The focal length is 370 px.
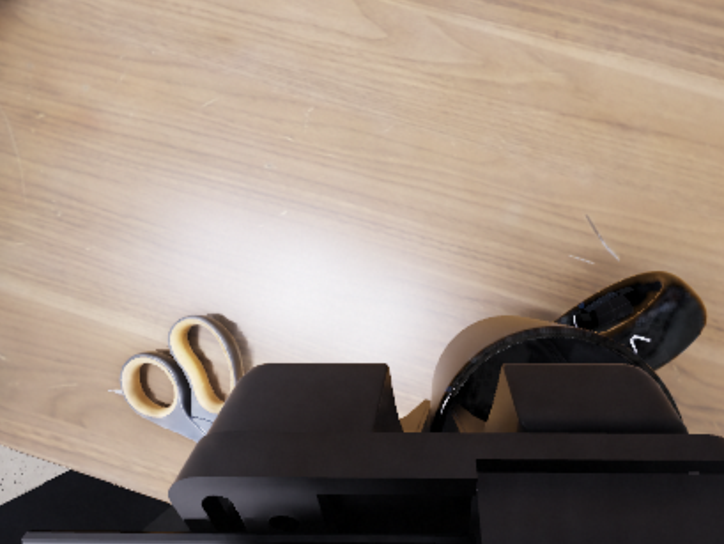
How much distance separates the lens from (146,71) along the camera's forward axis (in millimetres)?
312

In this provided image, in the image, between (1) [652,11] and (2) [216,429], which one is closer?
(2) [216,429]

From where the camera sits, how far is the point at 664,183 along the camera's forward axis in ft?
0.724

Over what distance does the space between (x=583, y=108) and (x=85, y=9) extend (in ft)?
1.211

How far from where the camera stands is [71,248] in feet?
1.057

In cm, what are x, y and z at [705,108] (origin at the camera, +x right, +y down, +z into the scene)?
(24.0, -11.2, 21.5)

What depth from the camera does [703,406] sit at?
0.211 m

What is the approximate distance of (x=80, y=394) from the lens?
318mm

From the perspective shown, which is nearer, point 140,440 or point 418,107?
point 418,107

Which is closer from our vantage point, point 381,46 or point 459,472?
point 459,472

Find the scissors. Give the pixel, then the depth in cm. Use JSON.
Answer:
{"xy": [192, 410], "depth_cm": 28.1}

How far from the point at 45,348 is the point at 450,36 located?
1.220 feet

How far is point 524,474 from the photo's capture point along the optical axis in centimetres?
3.4

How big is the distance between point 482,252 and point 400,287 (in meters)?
0.063

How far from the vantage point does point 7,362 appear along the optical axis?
1.089 feet

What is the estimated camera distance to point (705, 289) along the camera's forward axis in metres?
0.212

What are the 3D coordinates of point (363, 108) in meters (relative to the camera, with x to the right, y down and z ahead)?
(0.009, -0.115, 0.273)

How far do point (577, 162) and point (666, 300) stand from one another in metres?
0.148
